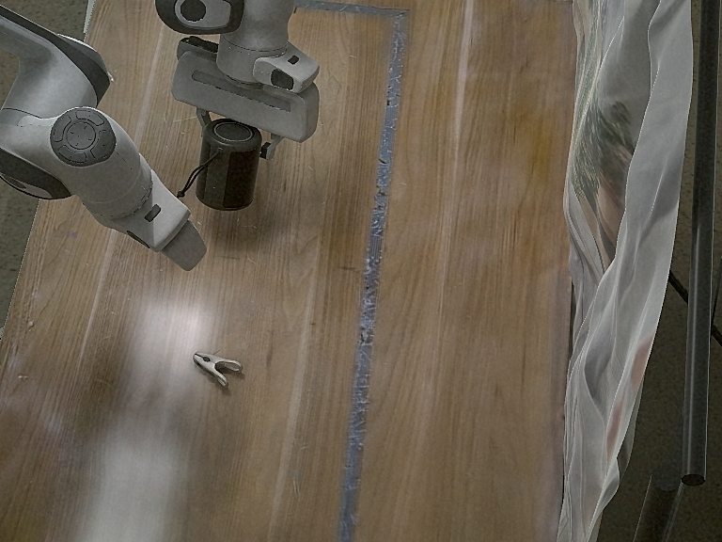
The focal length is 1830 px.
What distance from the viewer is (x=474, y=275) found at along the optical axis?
8.117 feet

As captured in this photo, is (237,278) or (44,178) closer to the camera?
(44,178)

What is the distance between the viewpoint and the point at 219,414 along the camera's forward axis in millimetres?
2329

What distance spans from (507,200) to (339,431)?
447 millimetres

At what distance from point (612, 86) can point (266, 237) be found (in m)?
0.734

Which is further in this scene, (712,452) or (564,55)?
(712,452)

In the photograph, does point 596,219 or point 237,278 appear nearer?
point 596,219

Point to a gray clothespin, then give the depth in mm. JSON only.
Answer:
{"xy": [211, 366], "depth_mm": 2354}

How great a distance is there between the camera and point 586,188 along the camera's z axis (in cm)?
215.4

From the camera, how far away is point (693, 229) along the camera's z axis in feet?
4.935

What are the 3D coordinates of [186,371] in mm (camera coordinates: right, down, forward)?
(-226, 130, 2367)

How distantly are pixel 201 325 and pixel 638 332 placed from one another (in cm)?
97.7

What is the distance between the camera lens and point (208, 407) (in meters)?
2.334

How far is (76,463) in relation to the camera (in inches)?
89.75

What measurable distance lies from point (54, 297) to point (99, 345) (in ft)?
0.330

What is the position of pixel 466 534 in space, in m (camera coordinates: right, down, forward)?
(0.129, 0.322, 2.233)

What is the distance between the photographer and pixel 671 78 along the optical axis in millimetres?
1602

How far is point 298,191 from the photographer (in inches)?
100.58
